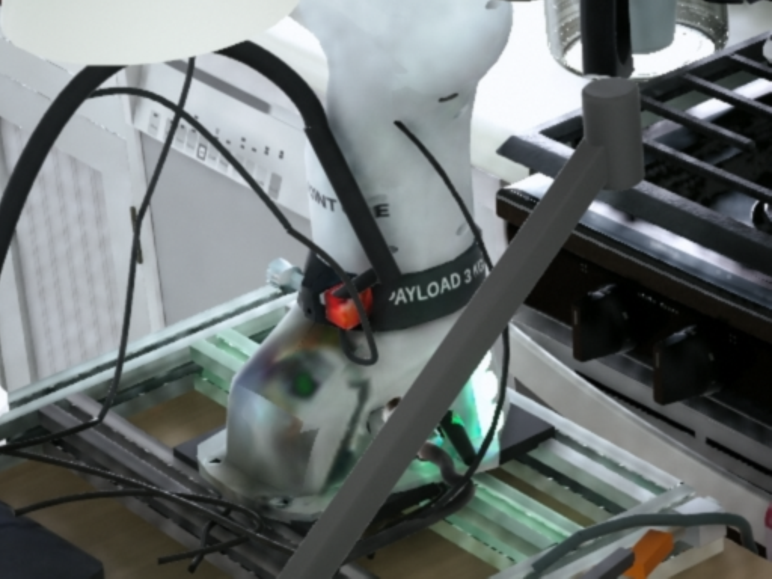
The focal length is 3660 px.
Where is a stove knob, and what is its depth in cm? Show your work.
Pixel: (620, 329)
Edge pixels: (571, 328), (637, 312)
Span in the image = sqrt((637 - 571)^2 + (328 - 312)^2) = 68 px
Actual span: about 5.1 cm
Distance from the camera = focal length * actual span / span in the image = 3660 * 5.1 / 68 = 274.5 cm
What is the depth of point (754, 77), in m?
2.998
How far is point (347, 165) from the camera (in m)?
2.386
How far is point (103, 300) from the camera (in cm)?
373.0
